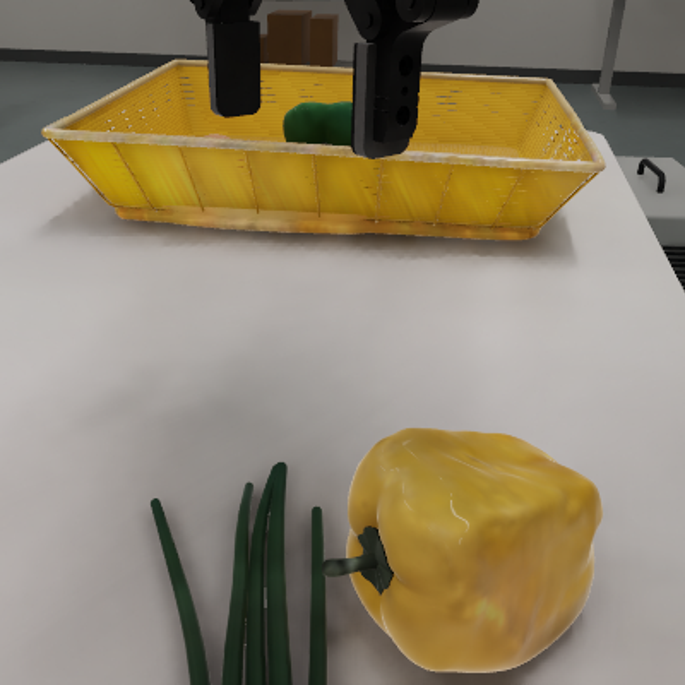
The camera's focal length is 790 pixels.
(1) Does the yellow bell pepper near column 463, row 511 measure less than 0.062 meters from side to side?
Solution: no
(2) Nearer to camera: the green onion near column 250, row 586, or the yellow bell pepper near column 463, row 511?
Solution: the yellow bell pepper
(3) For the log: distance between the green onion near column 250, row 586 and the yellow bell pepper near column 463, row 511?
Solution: 0.088 meters
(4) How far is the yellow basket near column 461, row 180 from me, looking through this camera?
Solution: 0.558 meters
